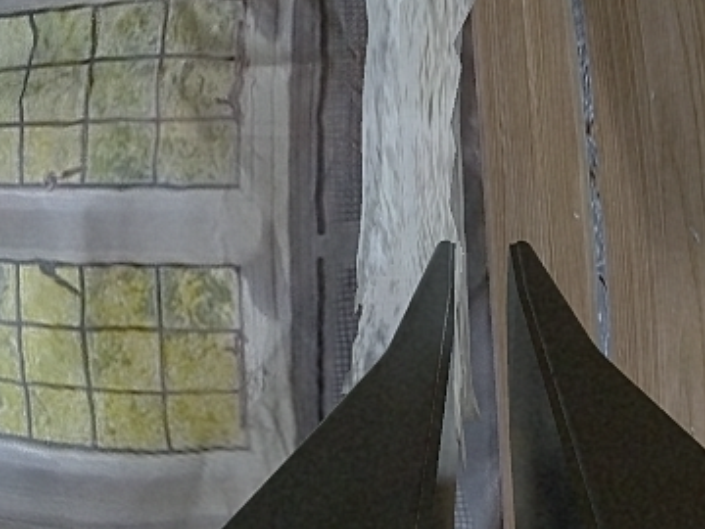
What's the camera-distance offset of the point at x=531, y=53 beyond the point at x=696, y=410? about 181 millimeters
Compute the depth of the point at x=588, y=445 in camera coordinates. about 53 millimeters
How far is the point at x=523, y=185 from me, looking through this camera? about 472 millimeters
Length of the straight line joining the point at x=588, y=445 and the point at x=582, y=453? about 1 millimeter
